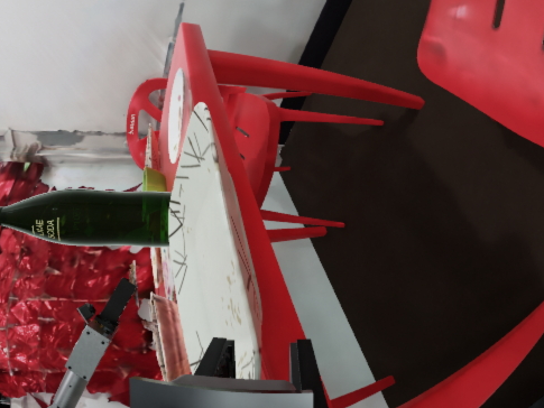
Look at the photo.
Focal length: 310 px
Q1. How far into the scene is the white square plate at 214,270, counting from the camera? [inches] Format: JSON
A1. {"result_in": 10}

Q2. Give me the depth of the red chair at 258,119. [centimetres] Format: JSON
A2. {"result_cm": 88}

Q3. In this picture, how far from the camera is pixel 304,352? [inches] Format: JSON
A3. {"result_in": 5}

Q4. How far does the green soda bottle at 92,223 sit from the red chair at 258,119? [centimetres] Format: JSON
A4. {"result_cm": 63}

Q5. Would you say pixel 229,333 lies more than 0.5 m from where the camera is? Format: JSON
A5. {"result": false}

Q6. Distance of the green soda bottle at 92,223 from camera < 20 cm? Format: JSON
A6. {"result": false}

